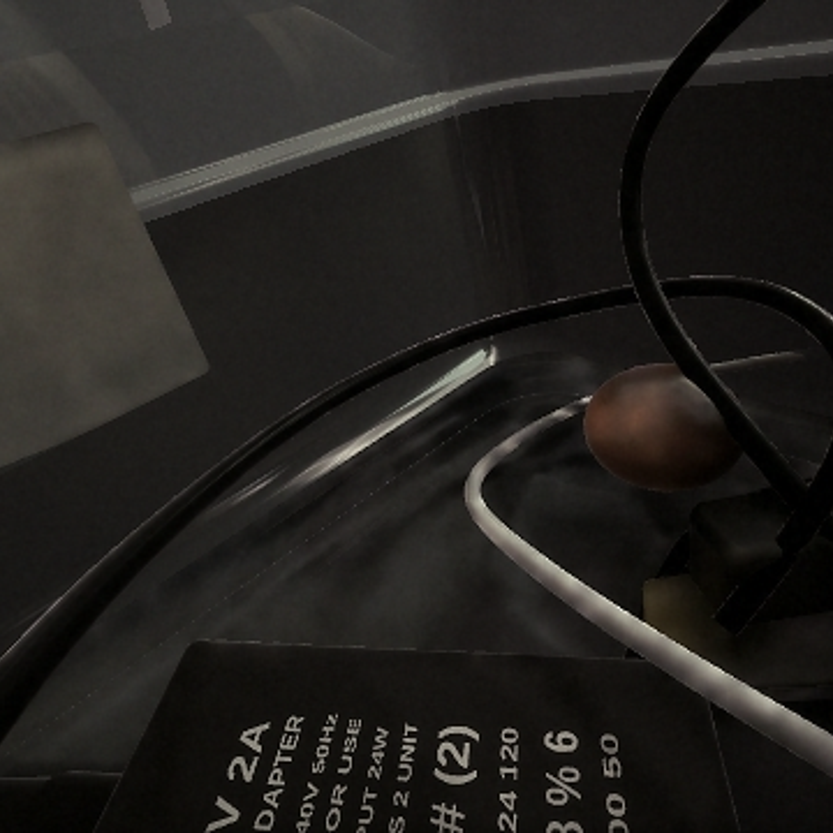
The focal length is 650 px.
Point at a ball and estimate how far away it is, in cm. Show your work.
Pixel: (665, 424)
Edges: (617, 374), (692, 488)
Apparent span = sqrt((692 - 617)**2 + (488 - 374)**2) = 136 px
Actual span ~ 2.8 cm
Depth = focal length * actual span / apparent span = 650 * 2.8 / 136 = 13.4 cm
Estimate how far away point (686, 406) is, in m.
0.128
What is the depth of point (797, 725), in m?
0.062
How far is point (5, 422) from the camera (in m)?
0.158
